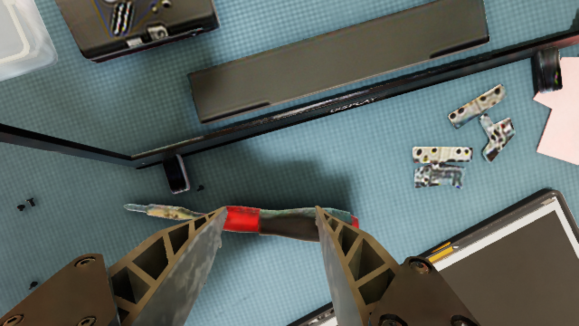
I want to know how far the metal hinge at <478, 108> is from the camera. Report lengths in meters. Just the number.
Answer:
0.173
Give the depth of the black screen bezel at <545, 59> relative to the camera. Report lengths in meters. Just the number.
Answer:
0.165
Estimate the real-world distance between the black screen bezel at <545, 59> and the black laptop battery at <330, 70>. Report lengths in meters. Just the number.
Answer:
0.149
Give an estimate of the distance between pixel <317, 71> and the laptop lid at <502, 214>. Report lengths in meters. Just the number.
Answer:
0.173
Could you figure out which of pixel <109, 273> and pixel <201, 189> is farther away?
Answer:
pixel <201, 189>
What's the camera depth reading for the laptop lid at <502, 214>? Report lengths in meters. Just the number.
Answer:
0.179
